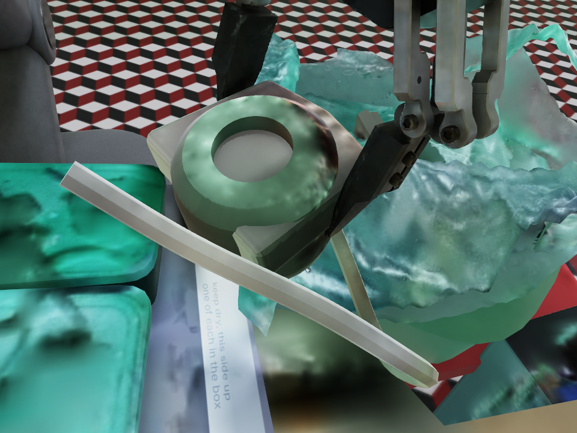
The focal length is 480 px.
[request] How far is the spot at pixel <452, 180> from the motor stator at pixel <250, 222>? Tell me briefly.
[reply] ~183 mm
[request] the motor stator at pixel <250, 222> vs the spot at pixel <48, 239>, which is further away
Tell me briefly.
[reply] The spot at pixel <48, 239>.
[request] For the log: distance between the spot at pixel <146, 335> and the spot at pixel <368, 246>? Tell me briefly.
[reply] That's roughly 170 mm.
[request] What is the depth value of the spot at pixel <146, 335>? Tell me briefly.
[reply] It's 342 mm away.
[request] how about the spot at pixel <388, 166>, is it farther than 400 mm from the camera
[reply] no
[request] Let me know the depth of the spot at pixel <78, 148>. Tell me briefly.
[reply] 1102 mm from the camera.
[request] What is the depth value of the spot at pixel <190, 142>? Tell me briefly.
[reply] I'd estimate 193 mm.
